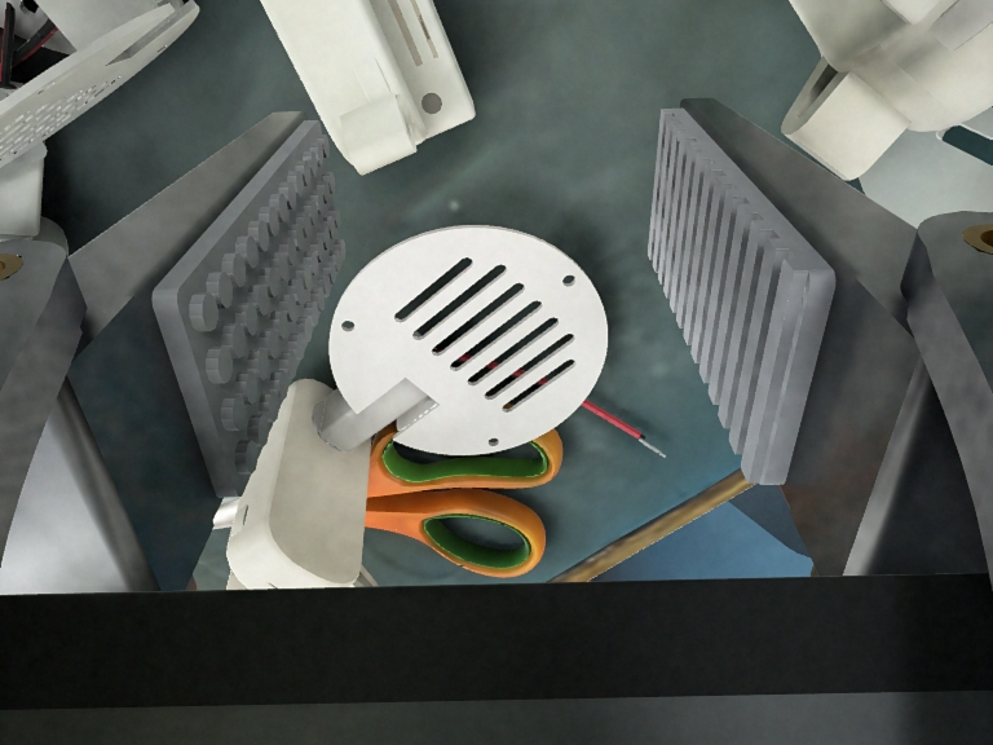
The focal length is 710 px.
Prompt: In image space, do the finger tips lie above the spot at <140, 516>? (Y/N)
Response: Y.

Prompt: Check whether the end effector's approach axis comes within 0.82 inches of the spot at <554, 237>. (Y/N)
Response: N.

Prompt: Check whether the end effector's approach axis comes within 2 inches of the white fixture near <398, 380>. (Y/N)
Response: N.

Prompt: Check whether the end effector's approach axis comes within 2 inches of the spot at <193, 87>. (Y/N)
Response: N.

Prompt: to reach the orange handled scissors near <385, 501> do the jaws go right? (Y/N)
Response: N.

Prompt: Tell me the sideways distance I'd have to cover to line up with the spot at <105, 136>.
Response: Left by 4.8 inches.

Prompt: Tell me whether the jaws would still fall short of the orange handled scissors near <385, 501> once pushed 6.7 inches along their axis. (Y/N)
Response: N.

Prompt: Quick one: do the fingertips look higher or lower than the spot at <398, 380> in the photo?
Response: Higher.

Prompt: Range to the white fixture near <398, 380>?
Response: Roughly 8.5 inches.

